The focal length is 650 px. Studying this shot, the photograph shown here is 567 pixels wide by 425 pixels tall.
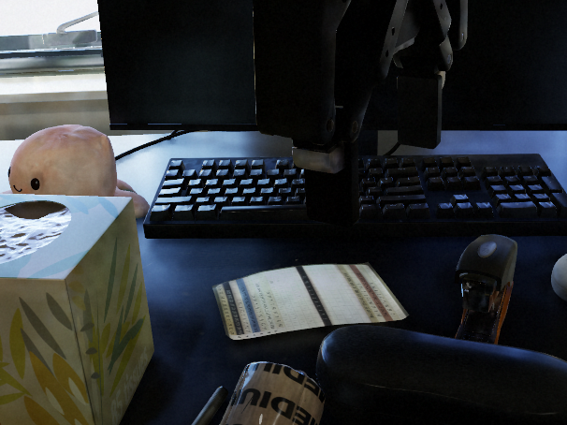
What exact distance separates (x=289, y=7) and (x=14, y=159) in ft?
1.75

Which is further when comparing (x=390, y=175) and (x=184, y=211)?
(x=390, y=175)

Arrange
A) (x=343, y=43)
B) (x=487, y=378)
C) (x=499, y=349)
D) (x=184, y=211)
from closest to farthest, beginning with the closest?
(x=343, y=43)
(x=487, y=378)
(x=499, y=349)
(x=184, y=211)

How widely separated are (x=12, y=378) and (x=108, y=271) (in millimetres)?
82

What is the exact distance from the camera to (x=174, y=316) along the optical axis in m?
0.54

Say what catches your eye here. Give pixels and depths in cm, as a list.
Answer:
- striped card (259, 307): 54.0 cm
- cable (159, 139): 96.1 cm
- pen (222, 394): 44.0 cm

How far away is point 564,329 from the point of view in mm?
508

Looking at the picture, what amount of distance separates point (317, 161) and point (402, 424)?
219 millimetres

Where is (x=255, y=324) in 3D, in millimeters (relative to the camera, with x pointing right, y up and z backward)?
(-22, -89, -518)

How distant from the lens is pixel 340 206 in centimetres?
26.2

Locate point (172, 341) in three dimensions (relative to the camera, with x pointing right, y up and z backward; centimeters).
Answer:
(-8.7, -10.1, -51.1)

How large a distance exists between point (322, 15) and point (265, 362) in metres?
0.22

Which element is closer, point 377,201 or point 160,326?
point 160,326

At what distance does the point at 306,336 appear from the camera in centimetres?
51.1

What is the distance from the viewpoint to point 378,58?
23.9 centimetres

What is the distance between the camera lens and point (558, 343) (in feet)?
1.62

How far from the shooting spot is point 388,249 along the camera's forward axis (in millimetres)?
638

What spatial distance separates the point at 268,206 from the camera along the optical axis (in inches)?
26.14
